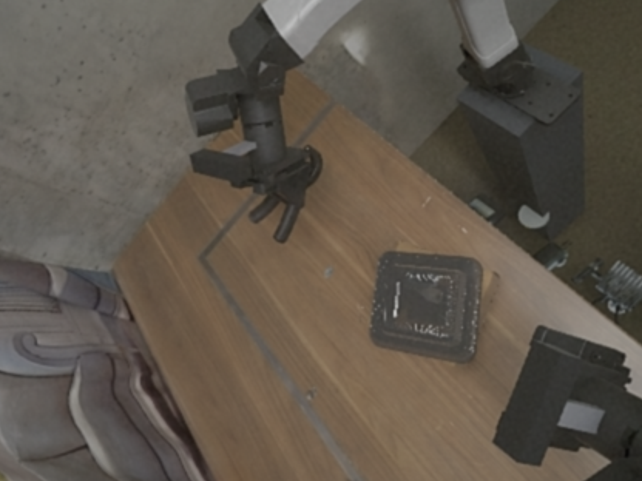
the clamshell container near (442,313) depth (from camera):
0.67 m
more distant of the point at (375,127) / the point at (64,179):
the point at (375,127)
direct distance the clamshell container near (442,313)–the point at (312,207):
0.41 m
